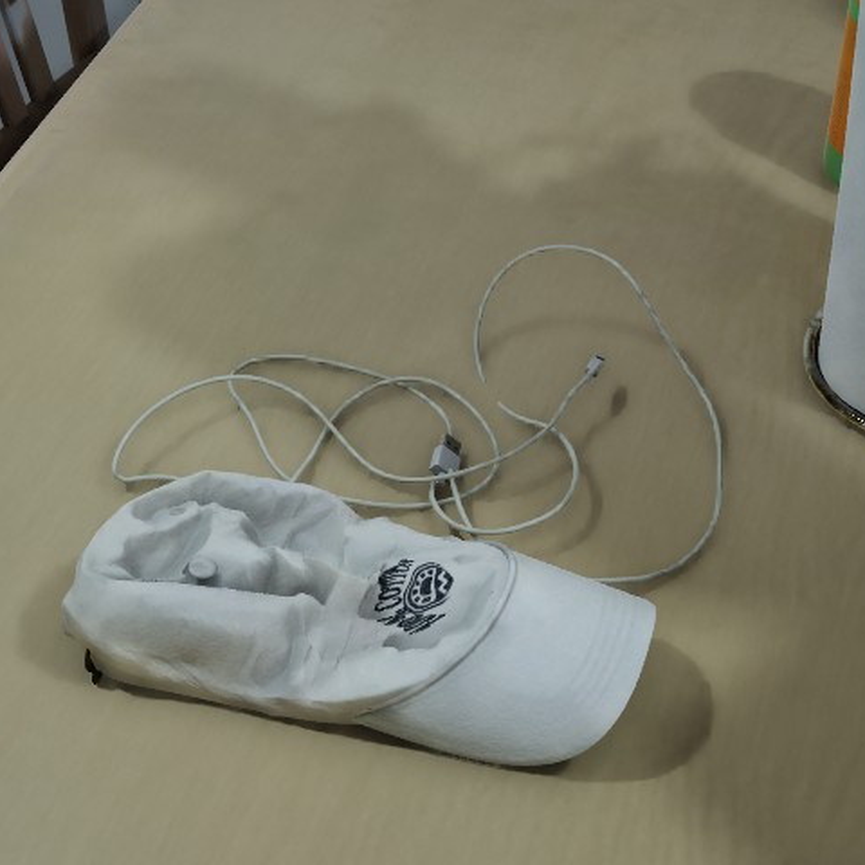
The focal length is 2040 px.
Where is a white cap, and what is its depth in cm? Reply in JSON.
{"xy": [332, 640], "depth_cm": 98.9}
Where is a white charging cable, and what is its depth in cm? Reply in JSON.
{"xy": [442, 474], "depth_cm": 110.6}
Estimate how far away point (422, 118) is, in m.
1.41
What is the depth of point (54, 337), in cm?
122.8
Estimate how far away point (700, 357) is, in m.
1.21
